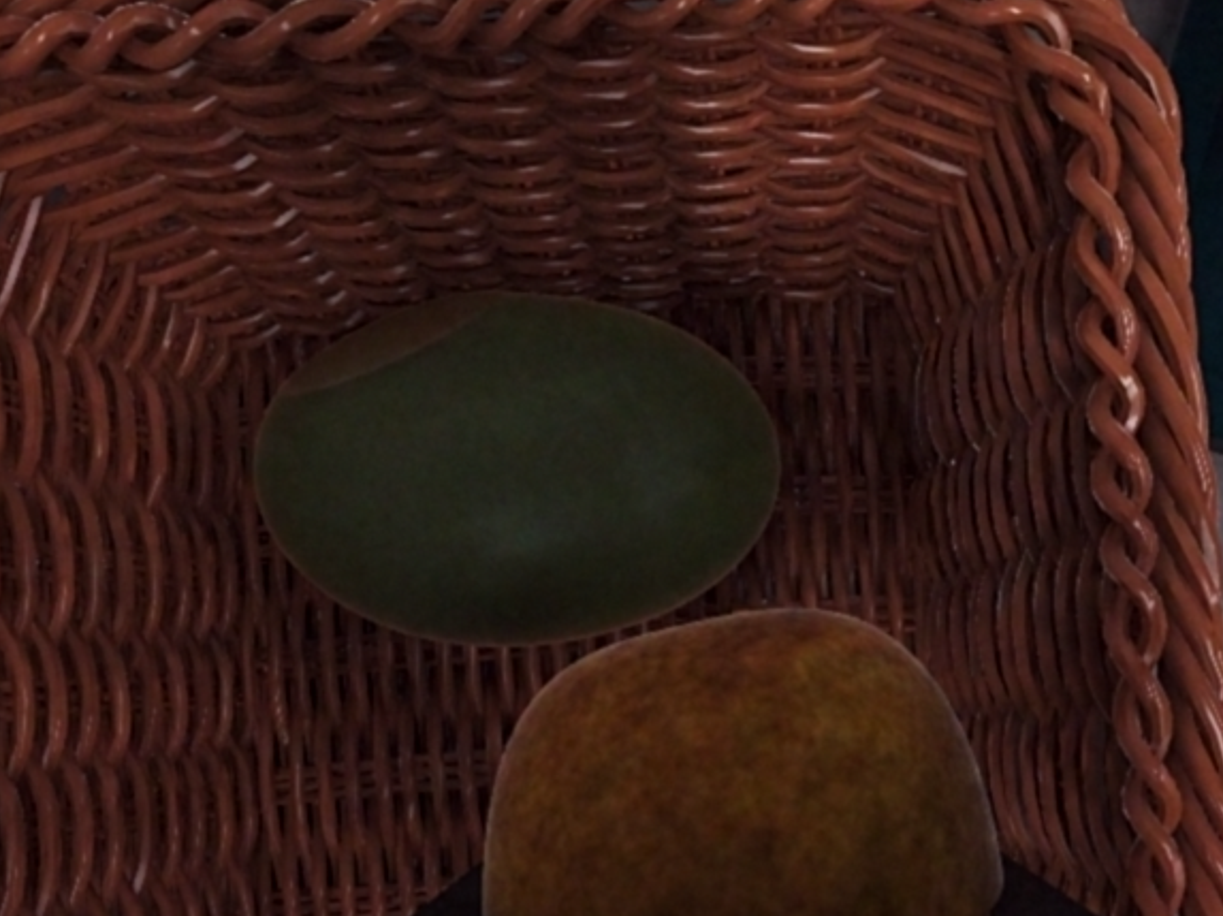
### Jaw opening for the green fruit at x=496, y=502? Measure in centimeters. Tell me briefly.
The breadth of the green fruit at x=496, y=502 is about 5.4 centimeters.

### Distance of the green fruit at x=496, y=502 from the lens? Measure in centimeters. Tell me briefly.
The distance between the lens and the green fruit at x=496, y=502 is 14.4 centimeters.

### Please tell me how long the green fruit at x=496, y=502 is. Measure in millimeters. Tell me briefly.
A ruler laid along the green fruit at x=496, y=502 would read about 80 millimeters.

